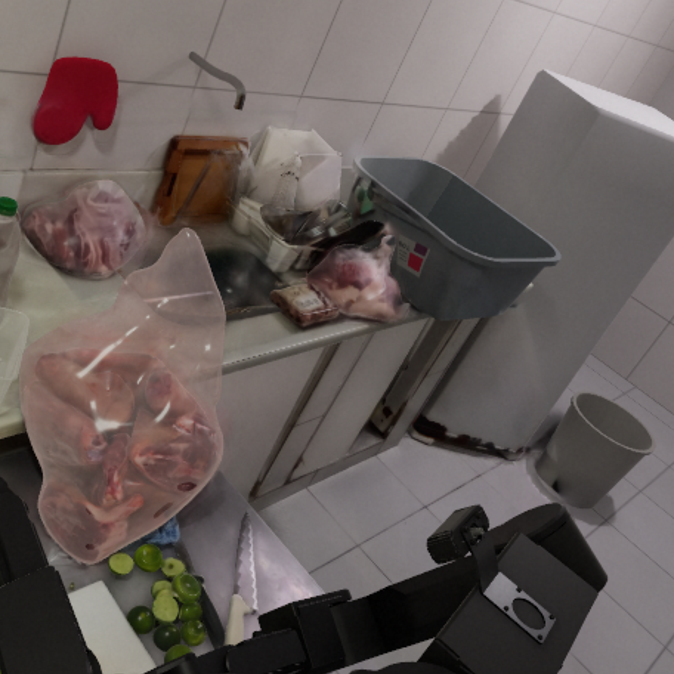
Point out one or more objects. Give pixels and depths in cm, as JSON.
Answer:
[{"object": "wooden tray", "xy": [216, 179], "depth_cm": 221.5}, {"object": "white kitchenware", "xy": [281, 160], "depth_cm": 224.3}]

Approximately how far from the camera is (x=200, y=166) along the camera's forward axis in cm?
214.6

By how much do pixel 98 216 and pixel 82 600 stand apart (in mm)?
901

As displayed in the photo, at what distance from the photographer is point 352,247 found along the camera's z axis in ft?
7.145

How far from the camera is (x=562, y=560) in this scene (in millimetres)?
1084

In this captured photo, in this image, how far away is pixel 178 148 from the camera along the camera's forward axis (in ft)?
6.698

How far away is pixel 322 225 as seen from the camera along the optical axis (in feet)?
7.289

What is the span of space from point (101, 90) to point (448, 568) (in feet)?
4.096

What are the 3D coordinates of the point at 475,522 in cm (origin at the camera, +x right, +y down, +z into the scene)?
(15.2, 20.9, 95.9)

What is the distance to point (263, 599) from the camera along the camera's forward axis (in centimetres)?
139.2

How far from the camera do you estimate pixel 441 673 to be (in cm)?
83.4

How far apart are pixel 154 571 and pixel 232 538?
0.183 metres

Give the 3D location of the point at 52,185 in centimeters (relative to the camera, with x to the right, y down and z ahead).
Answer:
(-69.3, -36.9, 181.5)

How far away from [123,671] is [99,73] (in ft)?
4.004

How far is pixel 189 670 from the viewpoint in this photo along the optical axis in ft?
3.381
